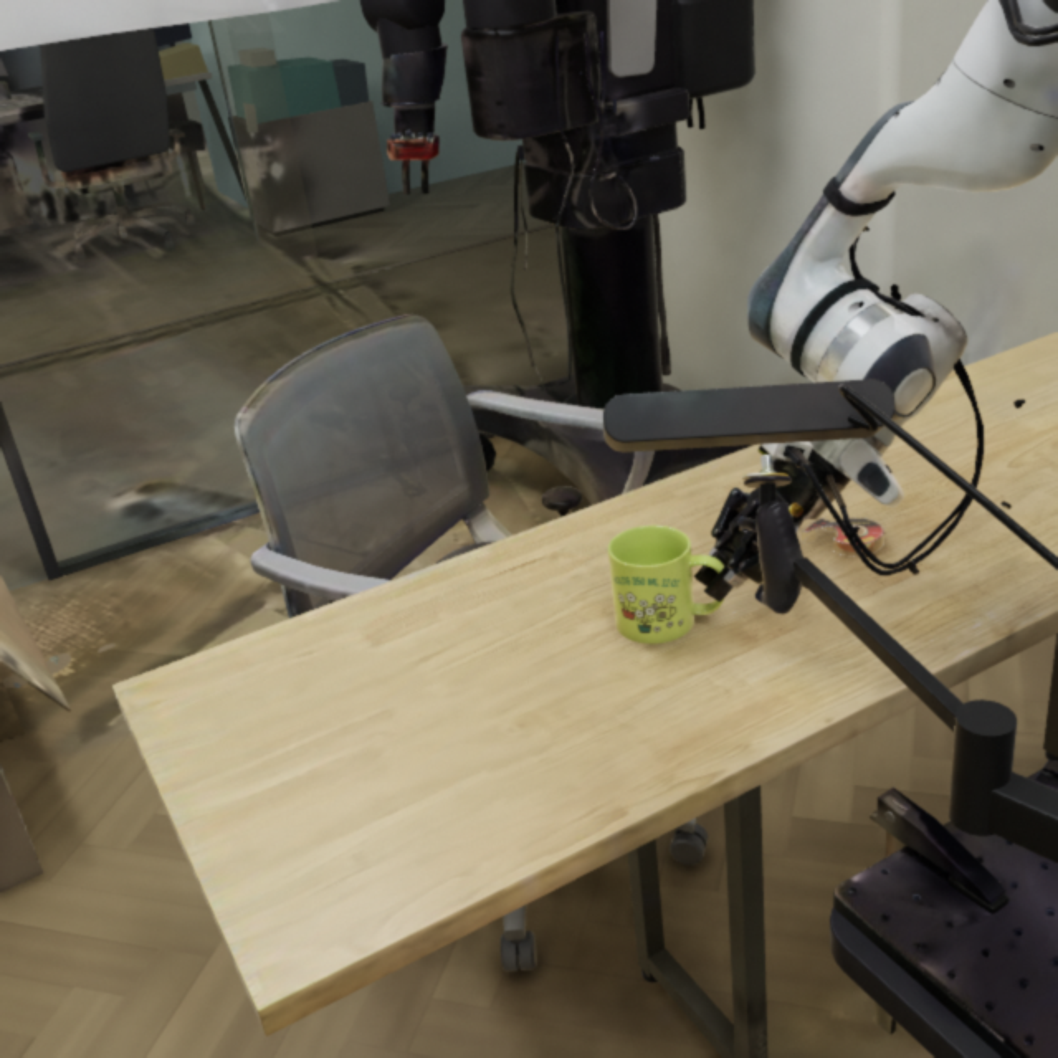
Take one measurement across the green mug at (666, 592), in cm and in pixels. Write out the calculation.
Real size ≈ 12.4 cm
Opposite edges: (666, 525), (666, 643)
Size in the image = 643 - 525 = 118 px
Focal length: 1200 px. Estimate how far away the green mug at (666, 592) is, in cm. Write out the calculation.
Depth = focal length · real size / size in the image = 1200 · 12.4 / 118 = 126.1 cm
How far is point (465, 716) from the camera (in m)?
1.18
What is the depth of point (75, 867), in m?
2.05
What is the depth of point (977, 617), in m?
1.23
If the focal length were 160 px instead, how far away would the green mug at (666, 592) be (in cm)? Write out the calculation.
Depth = focal length · real size / size in the image = 160 · 12.4 / 118 = 16.8 cm
